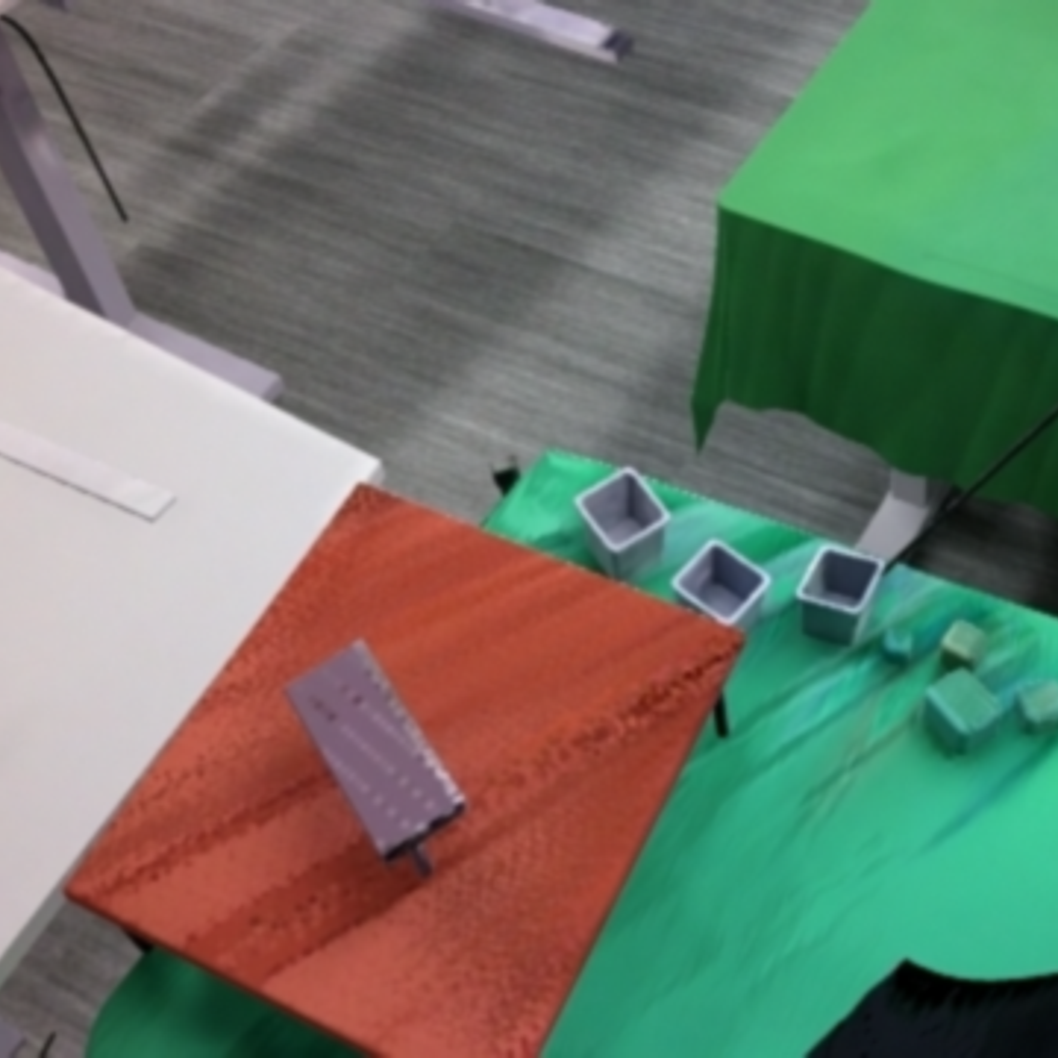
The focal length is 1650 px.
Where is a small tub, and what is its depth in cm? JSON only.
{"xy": [636, 515], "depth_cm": 116.3}
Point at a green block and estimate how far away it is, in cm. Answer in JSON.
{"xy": [950, 703], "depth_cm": 102.8}
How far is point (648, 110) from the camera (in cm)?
274.5
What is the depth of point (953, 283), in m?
1.449
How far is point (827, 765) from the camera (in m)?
1.045
